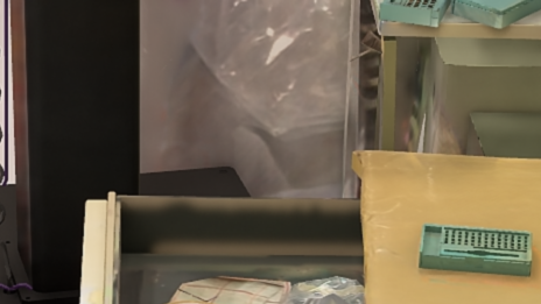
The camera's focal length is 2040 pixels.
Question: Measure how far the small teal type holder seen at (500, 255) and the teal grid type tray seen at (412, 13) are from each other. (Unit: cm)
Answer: Roughly 37 cm.

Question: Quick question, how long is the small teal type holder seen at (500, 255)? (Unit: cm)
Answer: Roughly 12 cm.

